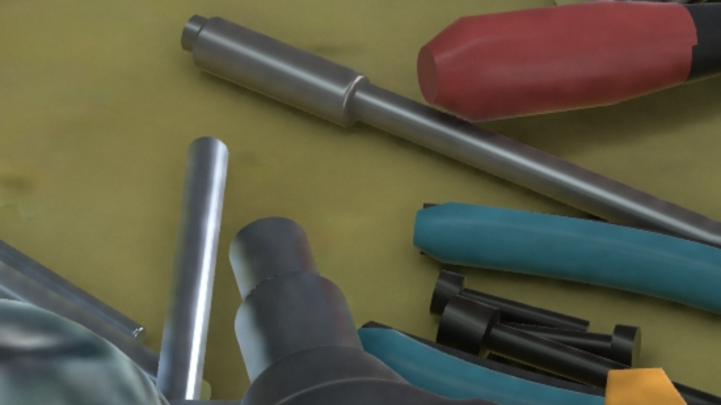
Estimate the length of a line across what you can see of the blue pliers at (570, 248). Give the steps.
Physical size ≈ 1.2 cm
Opposite edges: (565, 278), (577, 217)
Size in pixels = √((577 − 565)² + (278 − 217)²) = 62 px
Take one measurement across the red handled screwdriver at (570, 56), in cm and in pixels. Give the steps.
Physical size ≈ 2.2 cm
Opposite edges: (564, 5), (577, 108)
Size in pixels = √((577 − 564)² + (108 − 5)²) = 104 px
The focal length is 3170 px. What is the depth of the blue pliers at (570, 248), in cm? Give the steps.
Distance = focal length × physical size / size in pixels = 3170 × 1.2 / 62 = 61.4 cm
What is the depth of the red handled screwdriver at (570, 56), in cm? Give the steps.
Distance = focal length × physical size / size in pixels = 3170 × 2.2 / 104 = 67.1 cm
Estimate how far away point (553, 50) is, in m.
0.650
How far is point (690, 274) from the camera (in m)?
0.619
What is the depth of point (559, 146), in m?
0.667
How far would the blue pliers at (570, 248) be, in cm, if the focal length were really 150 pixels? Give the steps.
Distance = focal length × physical size / size in pixels = 150 × 1.2 / 62 = 2.9 cm
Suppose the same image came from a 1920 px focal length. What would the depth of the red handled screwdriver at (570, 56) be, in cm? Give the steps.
Distance = focal length × physical size / size in pixels = 1920 × 2.2 / 104 = 40.6 cm
